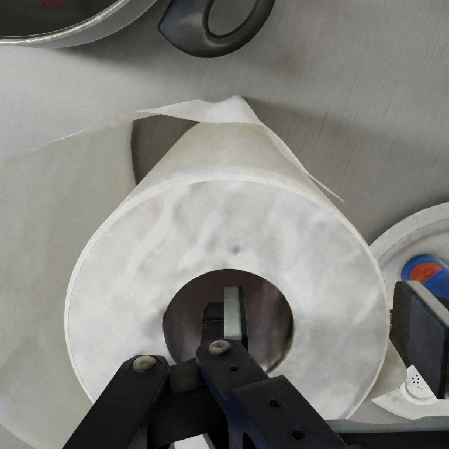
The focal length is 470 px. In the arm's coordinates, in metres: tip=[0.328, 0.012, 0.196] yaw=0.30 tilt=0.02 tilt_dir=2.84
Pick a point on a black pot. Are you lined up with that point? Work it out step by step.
Black pot: at (180, 25)
Spot straight below the gripper: (262, 172)
Error right in the image ≈ -0.056 m
Error up in the image ≈ 0.111 m
Image right, in the arm's axes = (cos(yaw), sin(yaw)) = (cos(0.30), sin(0.30)) = (0.955, 0.296)
Image up, in the arm's axes = (-sin(yaw), cos(yaw)) = (-0.296, 0.955)
Move = error right × image right + error up × image up = -0.056 × (0.955, 0.296) + 0.111 × (-0.296, 0.955) = (-0.086, 0.089) m
New position = tip + move = (0.328, 0.012) + (-0.086, 0.089) = (0.242, 0.101) m
Length of the move = √((-0.086)² + 0.089²) = 0.124 m
Lined up (within 0.02 m)? 0.124 ≥ 0.02, so no
